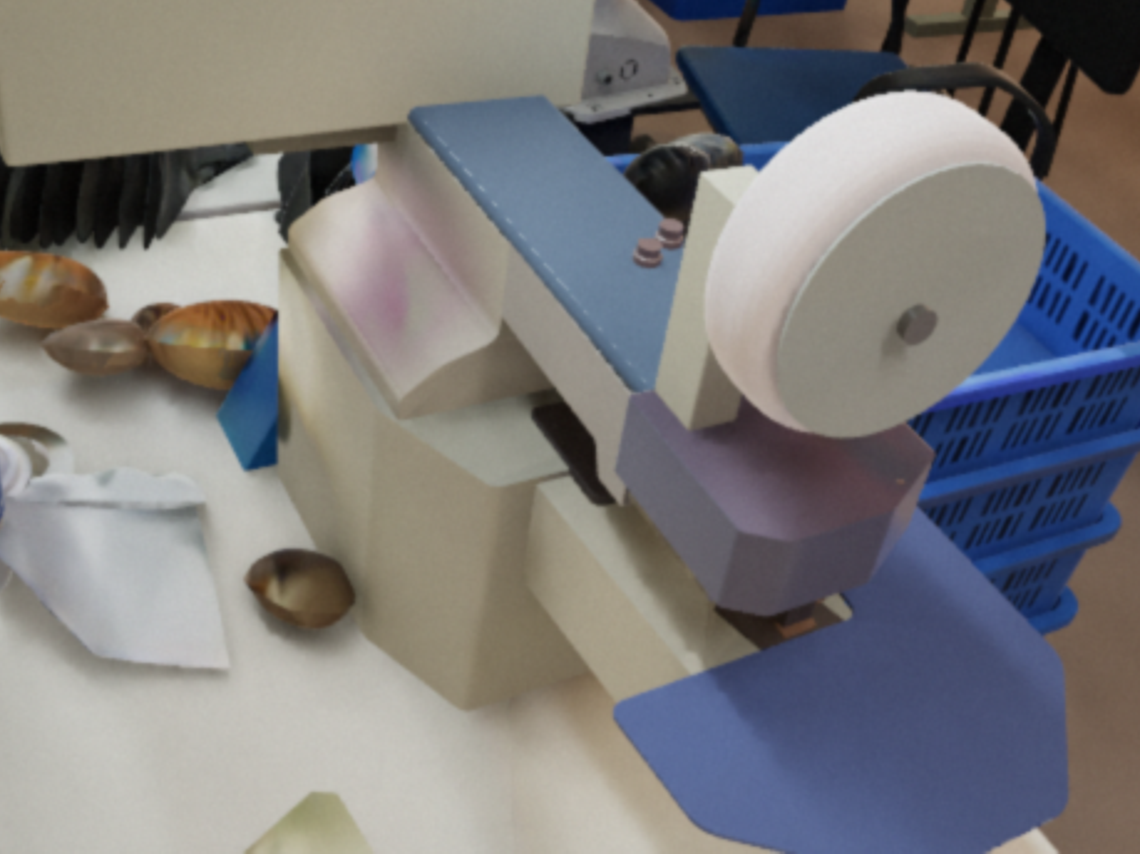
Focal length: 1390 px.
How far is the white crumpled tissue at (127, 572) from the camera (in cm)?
84.3
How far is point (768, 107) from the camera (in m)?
2.020
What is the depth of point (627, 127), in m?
1.508
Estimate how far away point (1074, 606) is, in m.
1.601
